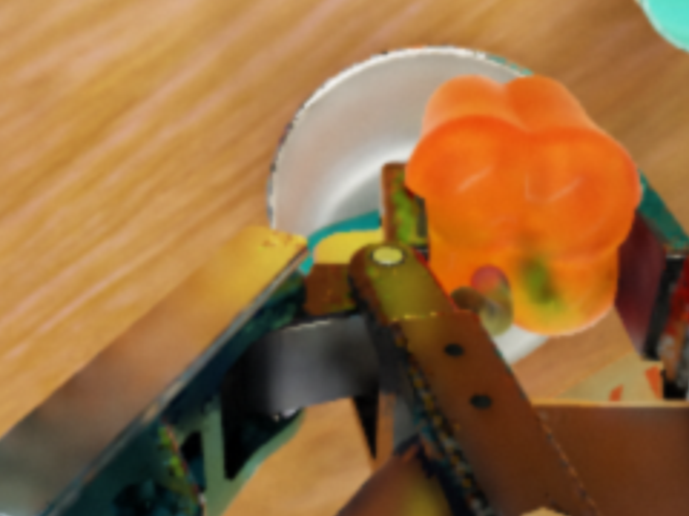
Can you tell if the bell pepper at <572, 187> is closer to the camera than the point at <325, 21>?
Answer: Yes
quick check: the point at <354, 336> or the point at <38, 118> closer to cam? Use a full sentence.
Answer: Out of the point at <354, 336> and the point at <38, 118>, closest to the camera is the point at <354, 336>.
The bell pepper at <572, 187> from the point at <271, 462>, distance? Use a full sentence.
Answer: The 3D distance between the bell pepper at <572, 187> and the point at <271, 462> comes to 25.8 centimetres.
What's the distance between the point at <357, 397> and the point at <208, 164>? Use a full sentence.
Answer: The segment joining the point at <357, 397> and the point at <208, 164> has a length of 18.1 centimetres.
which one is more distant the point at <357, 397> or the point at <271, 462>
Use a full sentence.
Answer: For the point at <357, 397> versus the point at <271, 462>, the deeper object is the point at <271, 462>.
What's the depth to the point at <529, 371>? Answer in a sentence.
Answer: The camera's distance to the point at <529, 371> comes out to 33.9 centimetres.
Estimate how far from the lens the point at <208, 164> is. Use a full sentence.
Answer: As far as I can tell, the point at <208, 164> is 29.5 centimetres from the camera.
